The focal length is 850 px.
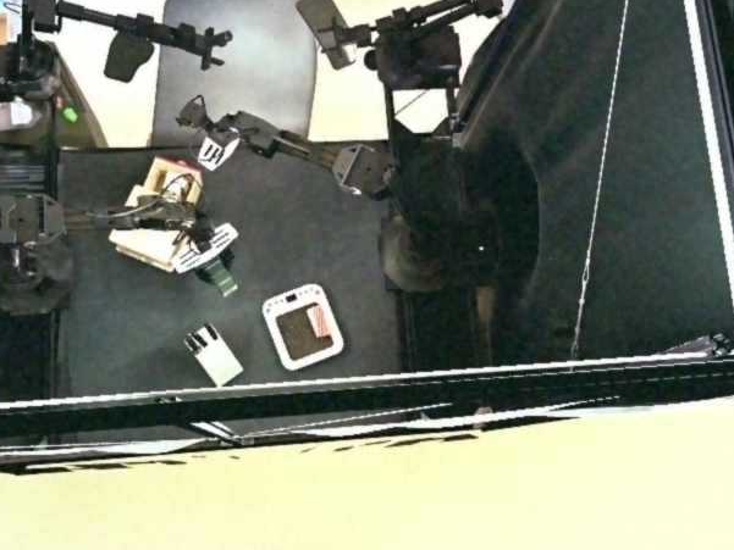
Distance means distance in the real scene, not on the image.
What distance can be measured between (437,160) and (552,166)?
2.214 feet

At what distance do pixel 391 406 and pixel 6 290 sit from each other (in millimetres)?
1499

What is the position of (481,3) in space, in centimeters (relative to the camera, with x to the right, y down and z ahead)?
(26.1, -62.0, 194.3)

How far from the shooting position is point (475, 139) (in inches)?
81.11

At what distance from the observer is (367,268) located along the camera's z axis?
84.26 inches

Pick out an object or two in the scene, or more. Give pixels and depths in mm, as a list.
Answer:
- toy stove (292, 316): 2063 mm

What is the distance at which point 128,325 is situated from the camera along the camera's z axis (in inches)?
81.00

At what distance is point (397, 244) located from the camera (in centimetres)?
206.1

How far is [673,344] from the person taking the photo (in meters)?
1.103

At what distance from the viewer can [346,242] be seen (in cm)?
215.0

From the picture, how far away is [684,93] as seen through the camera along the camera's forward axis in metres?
1.038

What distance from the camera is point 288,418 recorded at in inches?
80.50

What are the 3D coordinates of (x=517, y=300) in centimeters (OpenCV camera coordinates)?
(32.2, 5.5, 183.5)

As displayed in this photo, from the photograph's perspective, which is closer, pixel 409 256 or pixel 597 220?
pixel 597 220

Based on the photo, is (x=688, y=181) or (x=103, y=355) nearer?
(x=688, y=181)

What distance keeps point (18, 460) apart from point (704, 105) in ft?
5.458

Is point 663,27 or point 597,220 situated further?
point 597,220

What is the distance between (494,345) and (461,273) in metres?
0.233
